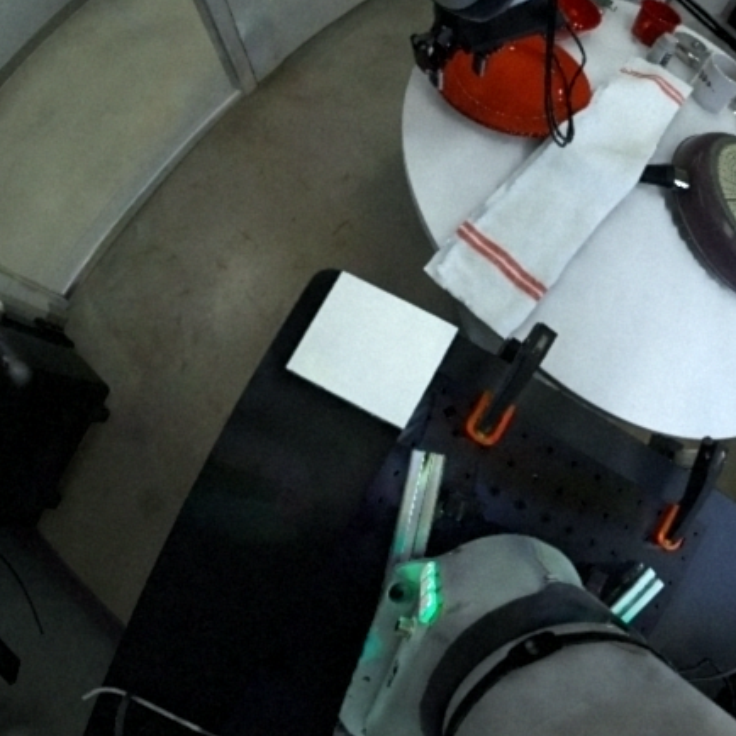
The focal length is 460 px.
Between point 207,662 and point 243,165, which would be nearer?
point 207,662

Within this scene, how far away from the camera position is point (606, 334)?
0.54 m

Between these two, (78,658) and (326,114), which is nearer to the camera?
(78,658)

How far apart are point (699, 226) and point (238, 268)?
1.25 metres

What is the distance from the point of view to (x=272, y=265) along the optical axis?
4.502 feet

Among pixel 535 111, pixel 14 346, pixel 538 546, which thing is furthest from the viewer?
pixel 14 346

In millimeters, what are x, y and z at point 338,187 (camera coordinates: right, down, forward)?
(-99, -587, 1402)

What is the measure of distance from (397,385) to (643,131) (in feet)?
2.08

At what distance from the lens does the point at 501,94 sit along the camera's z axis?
592 mm

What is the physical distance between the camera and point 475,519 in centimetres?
34.6

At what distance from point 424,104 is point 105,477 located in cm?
139.9

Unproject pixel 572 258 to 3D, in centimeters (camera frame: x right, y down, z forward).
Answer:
(27.3, -14.8, 55.6)

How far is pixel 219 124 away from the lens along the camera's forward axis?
1465 millimetres

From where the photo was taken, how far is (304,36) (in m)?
1.46

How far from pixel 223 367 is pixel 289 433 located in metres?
1.02

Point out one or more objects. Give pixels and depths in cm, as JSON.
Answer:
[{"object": "white towel", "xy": [601, 175], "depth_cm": 54.1}]

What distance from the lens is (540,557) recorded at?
0.911 ft

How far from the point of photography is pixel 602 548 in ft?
1.09
